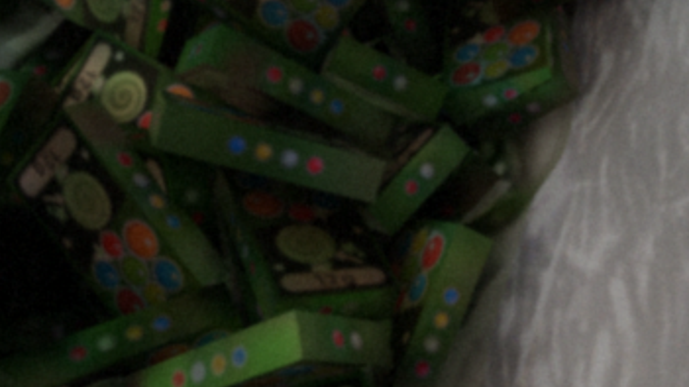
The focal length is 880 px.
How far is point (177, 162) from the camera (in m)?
0.305
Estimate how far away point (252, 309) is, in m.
0.303
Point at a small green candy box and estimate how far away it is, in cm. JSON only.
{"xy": [242, 144], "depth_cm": 29.1}
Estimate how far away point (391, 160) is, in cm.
34.9
